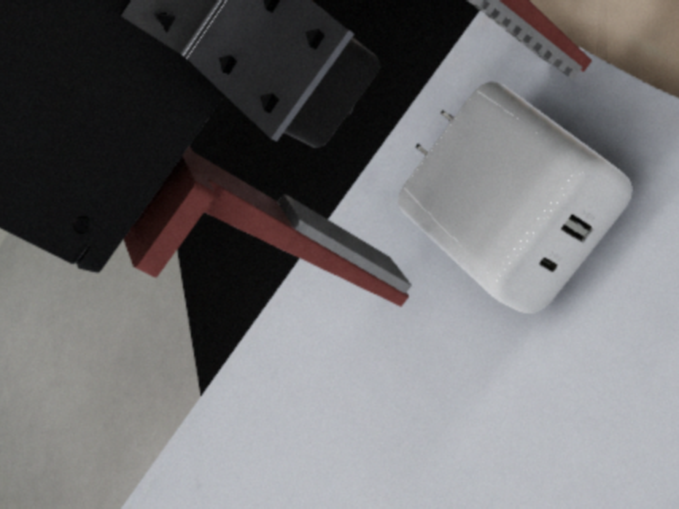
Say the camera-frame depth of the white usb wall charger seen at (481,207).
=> 32.3 cm
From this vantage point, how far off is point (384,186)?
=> 38.9 cm
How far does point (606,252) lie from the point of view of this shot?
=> 32.8 cm
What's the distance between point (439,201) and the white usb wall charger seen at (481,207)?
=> 1.5 cm
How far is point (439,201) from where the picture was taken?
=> 33.3 cm
